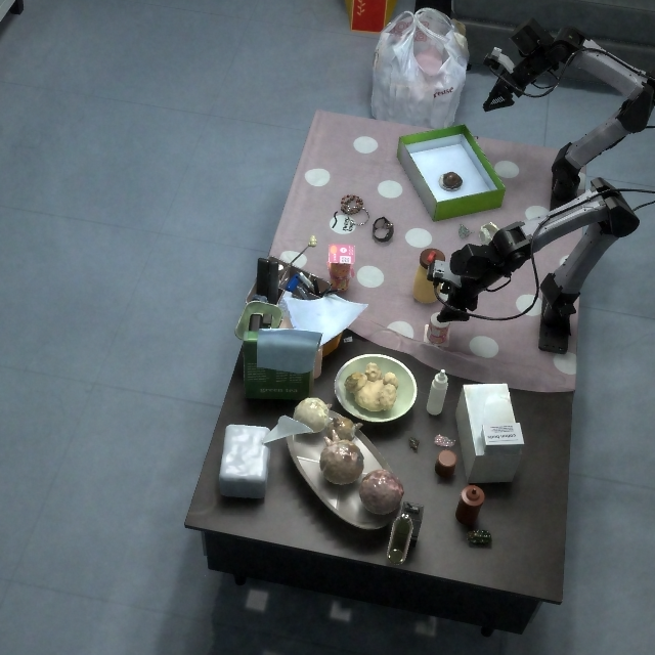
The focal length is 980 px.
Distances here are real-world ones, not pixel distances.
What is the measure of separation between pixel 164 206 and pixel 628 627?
1.919 metres

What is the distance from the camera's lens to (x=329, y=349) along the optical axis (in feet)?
7.557

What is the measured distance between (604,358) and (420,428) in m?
0.939

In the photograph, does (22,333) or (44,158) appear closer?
(22,333)

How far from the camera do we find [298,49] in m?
3.837

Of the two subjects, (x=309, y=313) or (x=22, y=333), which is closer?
(x=309, y=313)

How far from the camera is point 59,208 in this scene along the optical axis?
10.634ft

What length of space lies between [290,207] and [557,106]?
148.9 centimetres

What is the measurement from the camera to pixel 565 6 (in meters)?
3.458

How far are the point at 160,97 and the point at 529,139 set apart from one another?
136.1 centimetres

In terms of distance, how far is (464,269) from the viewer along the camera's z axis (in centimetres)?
212.7

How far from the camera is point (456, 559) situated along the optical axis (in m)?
2.049

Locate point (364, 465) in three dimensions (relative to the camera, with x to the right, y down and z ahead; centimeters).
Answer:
(8.0, 29.7, 211.4)

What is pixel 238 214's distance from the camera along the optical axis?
3258 mm

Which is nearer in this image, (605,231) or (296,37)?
(605,231)

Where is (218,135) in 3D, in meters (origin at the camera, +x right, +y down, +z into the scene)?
(-0.389, -0.684, 3.500)

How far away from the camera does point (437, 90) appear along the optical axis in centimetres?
338.7
